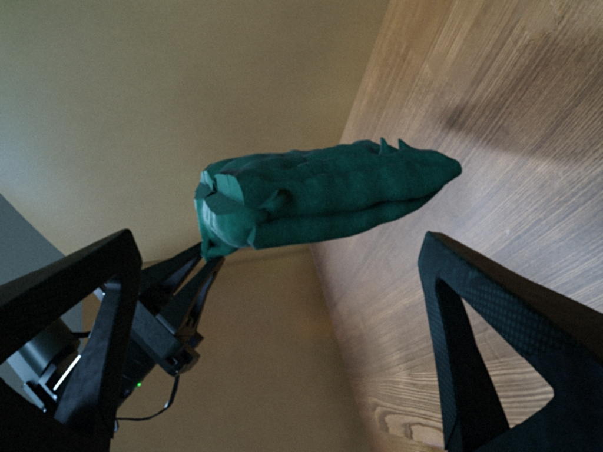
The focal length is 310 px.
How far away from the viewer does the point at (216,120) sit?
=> 52.4 centimetres
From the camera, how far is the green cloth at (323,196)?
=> 18.7 centimetres
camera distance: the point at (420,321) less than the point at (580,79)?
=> no
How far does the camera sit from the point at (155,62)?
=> 38.0 centimetres
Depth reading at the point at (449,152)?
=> 35.0 centimetres
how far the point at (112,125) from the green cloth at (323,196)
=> 46.2 centimetres
